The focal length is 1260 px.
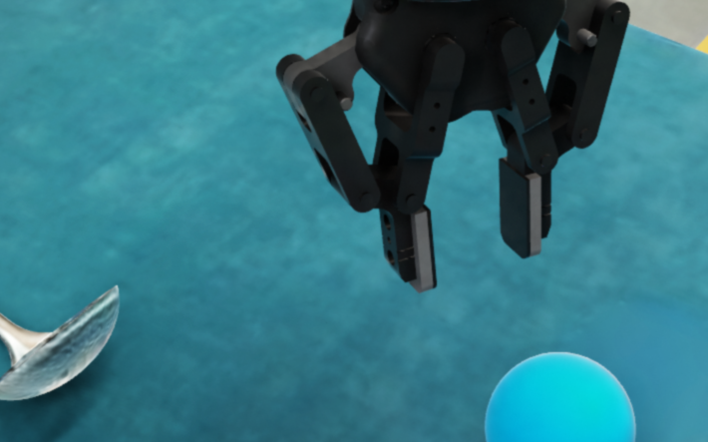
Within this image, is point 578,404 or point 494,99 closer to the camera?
point 494,99

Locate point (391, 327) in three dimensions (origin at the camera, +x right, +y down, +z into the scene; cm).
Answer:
(1.8, 5.2, 61.6)

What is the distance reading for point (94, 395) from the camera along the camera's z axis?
1.937ft

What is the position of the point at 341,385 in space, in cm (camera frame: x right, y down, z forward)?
(-0.6, 7.7, 59.0)

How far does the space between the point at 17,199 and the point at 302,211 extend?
0.157m

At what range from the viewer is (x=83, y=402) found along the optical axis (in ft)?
1.928

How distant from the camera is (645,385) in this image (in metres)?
0.583

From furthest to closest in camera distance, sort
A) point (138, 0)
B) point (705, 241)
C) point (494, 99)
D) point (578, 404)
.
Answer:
point (138, 0) > point (705, 241) > point (578, 404) > point (494, 99)

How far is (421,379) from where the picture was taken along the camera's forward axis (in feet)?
1.937

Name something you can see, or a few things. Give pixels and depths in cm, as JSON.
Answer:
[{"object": "blue ball", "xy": [572, 412], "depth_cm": 49.7}, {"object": "silver ladle", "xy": [82, 336], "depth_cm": 55.4}]

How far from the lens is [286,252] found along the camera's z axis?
0.658 meters

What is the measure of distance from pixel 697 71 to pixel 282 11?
271 mm

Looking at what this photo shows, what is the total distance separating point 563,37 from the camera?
1.560 ft

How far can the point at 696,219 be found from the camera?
26.28 inches

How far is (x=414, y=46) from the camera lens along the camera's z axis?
1.443ft

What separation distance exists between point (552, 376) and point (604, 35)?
138 millimetres

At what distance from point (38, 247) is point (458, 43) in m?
0.310

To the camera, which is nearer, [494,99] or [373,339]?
[494,99]
